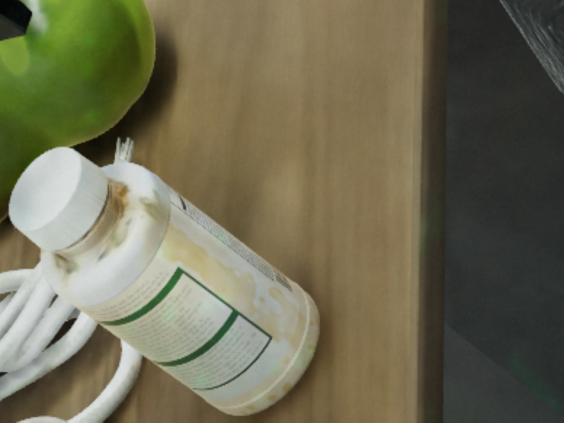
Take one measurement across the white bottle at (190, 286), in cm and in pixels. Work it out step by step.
Actual size ≈ 4.2 cm
Endpoints: (141, 354), (229, 233)
Size in pixels = √((229 - 141)² + (354 - 233)²) = 150 px
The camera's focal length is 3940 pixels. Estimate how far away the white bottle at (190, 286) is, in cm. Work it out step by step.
Depth = focal length × actual size / size in pixels = 3940 × 4.2 / 150 = 110.3 cm
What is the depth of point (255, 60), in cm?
120.4
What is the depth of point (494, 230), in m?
1.539
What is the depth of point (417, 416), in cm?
106.7
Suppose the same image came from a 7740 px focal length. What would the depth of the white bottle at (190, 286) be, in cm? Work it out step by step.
Depth = focal length × actual size / size in pixels = 7740 × 4.2 / 150 = 216.7 cm
